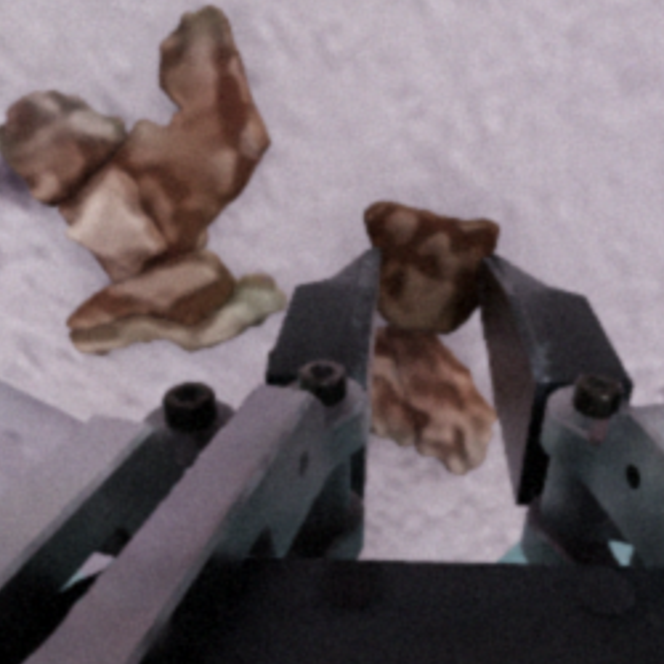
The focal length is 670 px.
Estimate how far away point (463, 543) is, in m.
0.200
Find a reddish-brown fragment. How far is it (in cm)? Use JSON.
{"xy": [413, 280], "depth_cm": 13.6}
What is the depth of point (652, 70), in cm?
13.7
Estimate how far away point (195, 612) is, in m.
0.043
